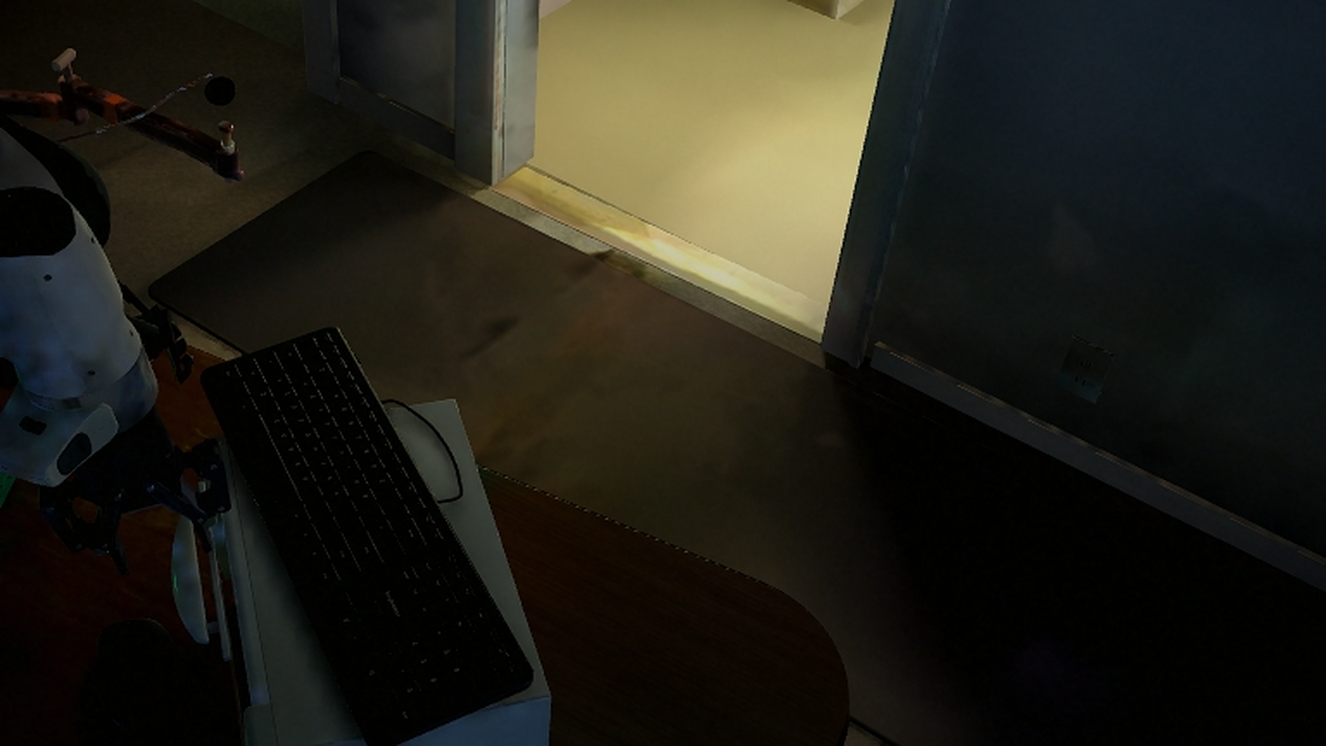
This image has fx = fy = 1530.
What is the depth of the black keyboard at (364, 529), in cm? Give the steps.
Actual size ~ 13.6 cm
Endpoints: (285, 566), (434, 497)
Size in pixels = sqrt((434 - 285)**2 + (566 - 497)**2) = 164 px
Depth = focal length * actual size / size in pixels = 1530 * 13.6 / 164 = 126.9 cm
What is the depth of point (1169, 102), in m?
2.383
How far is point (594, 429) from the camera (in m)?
2.793
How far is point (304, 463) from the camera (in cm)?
132.8
